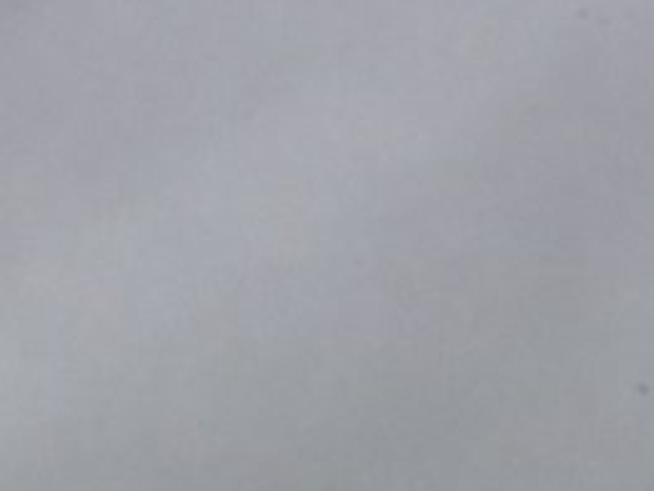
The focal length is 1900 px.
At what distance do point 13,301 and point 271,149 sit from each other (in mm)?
50

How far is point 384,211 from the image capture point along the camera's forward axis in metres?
0.31

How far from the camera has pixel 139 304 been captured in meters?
0.30

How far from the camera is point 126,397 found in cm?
29.5

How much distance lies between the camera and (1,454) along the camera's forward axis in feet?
0.95

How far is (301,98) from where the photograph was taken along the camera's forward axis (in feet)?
1.05

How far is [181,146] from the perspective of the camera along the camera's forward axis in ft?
1.04

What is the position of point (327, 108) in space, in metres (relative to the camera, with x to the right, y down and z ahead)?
(0.000, -0.023, 0.321)

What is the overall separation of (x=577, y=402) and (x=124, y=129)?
3.43 inches

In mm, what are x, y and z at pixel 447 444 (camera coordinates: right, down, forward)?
(19, 31, 295)

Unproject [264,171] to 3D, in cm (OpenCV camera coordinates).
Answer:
(-1.0, -1.2, 31.5)

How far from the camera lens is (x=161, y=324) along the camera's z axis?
11.86 inches

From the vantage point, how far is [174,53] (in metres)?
0.32

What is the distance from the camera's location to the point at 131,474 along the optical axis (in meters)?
0.29
